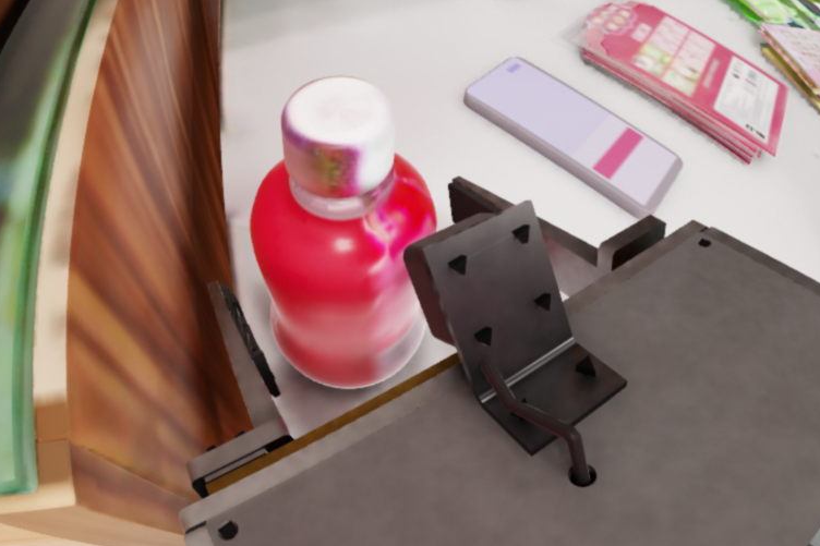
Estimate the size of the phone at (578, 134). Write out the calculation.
Actual span: about 15.5 cm
Opposite edges: (486, 74), (667, 193)
Span in the image = sqrt((667 - 486)^2 + (193 - 74)^2) = 217 px
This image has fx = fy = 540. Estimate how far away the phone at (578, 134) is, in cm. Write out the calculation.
Depth = focal length * actual span / span in the image = 540 * 15.5 / 217 = 38.6 cm
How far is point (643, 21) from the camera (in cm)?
47.0
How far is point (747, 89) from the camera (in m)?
0.441
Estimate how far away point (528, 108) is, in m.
0.371
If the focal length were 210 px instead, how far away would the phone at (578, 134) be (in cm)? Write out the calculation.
Depth = focal length * actual span / span in the image = 210 * 15.5 / 217 = 15.0 cm
